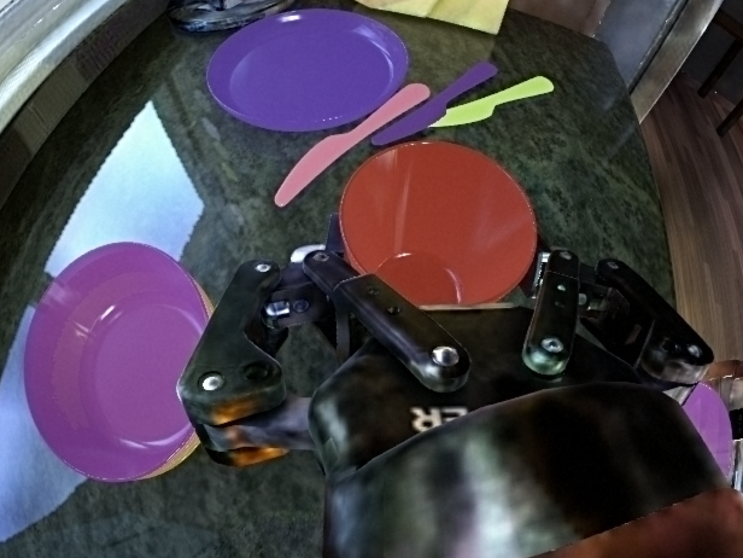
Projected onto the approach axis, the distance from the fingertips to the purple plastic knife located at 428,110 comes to 162 mm.
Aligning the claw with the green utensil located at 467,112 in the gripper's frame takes 64 mm right and 32 mm up.
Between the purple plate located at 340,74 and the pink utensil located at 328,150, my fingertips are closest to the pink utensil.
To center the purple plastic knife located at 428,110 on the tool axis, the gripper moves 28 mm right and 34 mm up.
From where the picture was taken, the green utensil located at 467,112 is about 308 mm away.
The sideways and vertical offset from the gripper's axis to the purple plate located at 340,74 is 47 mm left and 63 mm up.
